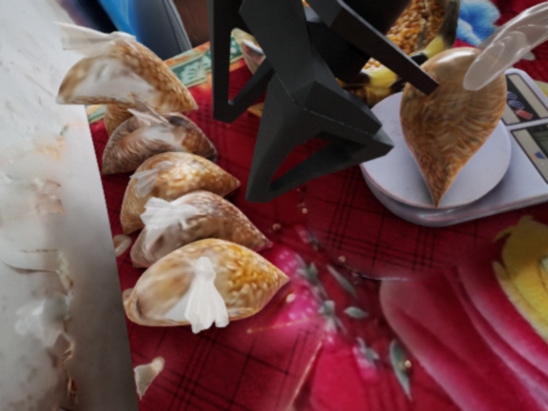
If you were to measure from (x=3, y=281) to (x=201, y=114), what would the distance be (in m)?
0.310

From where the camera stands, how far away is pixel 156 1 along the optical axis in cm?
103.5

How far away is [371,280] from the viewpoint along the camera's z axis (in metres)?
0.255

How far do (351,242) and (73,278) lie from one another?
416 millimetres

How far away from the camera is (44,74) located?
1.676 ft

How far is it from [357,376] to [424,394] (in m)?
0.052

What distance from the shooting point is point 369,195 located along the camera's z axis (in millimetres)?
295

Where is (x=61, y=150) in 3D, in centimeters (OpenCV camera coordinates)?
(-37.0, -9.5, 48.6)

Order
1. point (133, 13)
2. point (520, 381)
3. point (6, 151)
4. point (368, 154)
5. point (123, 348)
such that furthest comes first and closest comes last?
point (133, 13), point (123, 348), point (6, 151), point (520, 381), point (368, 154)

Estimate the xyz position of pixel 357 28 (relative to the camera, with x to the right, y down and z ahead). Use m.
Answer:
(0.025, -0.052, 0.078)

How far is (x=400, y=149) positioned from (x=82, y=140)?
0.583 meters

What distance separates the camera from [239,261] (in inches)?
8.62

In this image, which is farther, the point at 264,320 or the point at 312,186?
the point at 312,186

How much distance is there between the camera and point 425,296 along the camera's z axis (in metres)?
0.239

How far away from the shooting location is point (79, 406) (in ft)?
1.185

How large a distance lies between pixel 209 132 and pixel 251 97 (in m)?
0.198

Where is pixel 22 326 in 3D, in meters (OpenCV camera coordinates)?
(-0.296, 0.144, 0.329)

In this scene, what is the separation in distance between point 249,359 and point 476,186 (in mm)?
258

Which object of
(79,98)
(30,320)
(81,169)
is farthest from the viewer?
(81,169)

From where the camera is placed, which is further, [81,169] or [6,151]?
[81,169]

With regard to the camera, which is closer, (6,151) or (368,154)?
(368,154)

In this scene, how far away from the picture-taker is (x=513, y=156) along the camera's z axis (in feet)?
0.844

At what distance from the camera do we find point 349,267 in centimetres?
26.5
